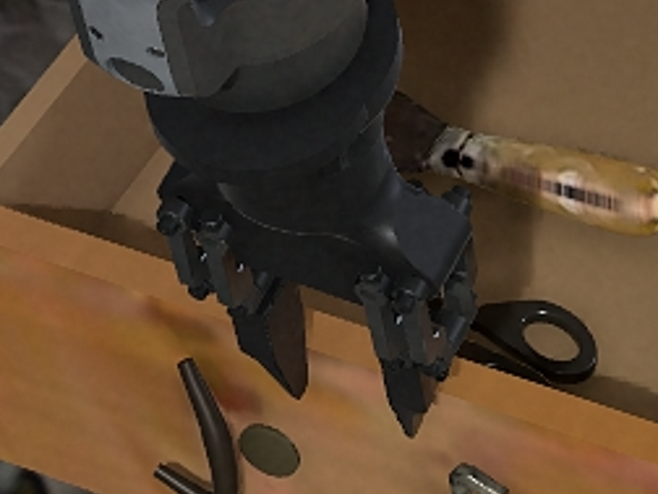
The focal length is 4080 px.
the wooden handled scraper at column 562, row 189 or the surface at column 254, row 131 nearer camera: the surface at column 254, row 131
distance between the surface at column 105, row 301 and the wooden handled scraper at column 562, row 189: 0.7 ft
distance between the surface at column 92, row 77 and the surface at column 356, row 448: 0.6 ft
